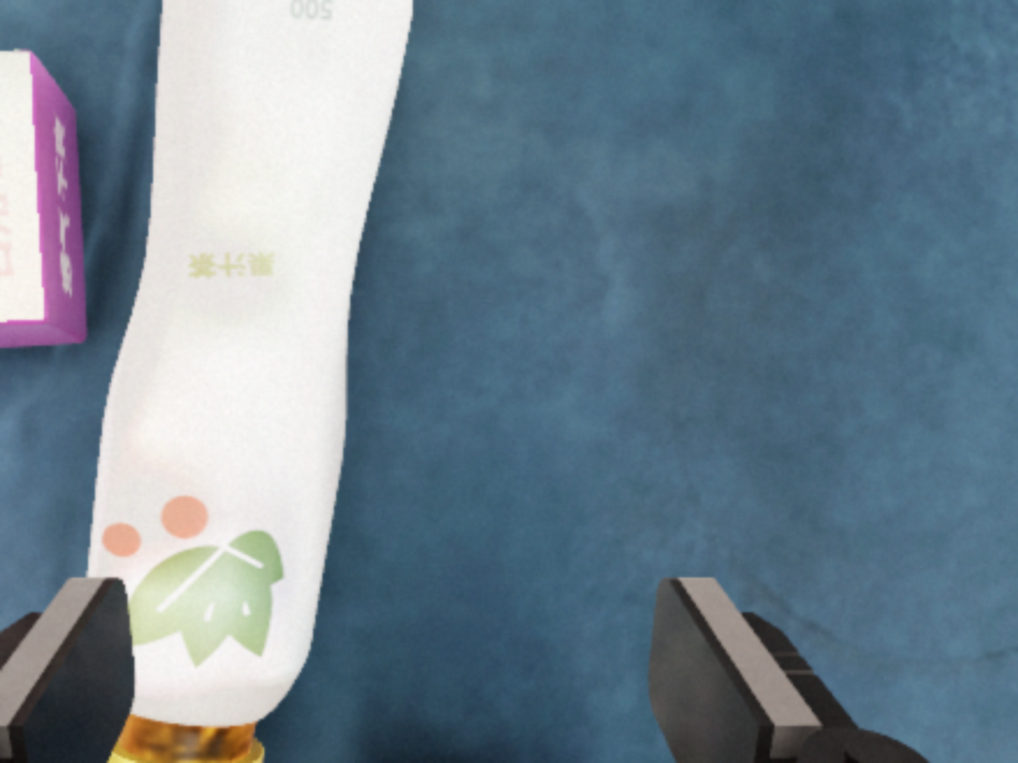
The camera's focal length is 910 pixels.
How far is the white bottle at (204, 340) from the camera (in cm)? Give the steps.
Actual size ≈ 5.3 cm
Edges: (127, 328), (345, 362)
Apparent size = sqrt((345 - 127)^2 + (362 - 328)^2) = 221 px
Depth = focal length * actual size / apparent size = 910 * 5.3 / 221 = 21.8 cm
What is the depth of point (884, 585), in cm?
28.2
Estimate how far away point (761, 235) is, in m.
0.282
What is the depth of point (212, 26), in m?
0.209
